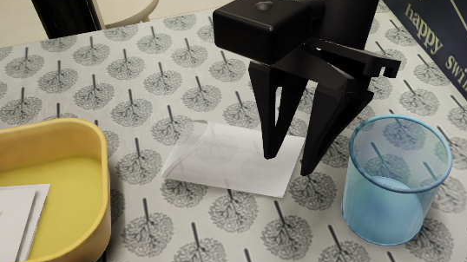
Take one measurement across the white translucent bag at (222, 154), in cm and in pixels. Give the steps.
Physical size ~ 14.3 cm
Edges: (173, 146), (294, 167)
Size in the image = sqrt((294 - 173)**2 + (167 - 146)**2) = 123 px
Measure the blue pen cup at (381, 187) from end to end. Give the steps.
Physical size ~ 12.8 cm
Edges: (357, 235), (418, 119)
Size in the image = sqrt((418 - 357)**2 + (235 - 119)**2) = 131 px
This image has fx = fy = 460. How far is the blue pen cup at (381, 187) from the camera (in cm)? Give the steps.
Depth = focal length * physical size / size in the image = 460 * 12.8 / 131 = 44.9 cm
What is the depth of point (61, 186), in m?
0.49
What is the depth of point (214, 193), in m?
0.49
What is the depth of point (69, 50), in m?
0.66
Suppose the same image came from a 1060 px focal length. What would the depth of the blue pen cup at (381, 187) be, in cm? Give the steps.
Depth = focal length * physical size / size in the image = 1060 * 12.8 / 131 = 103.6 cm
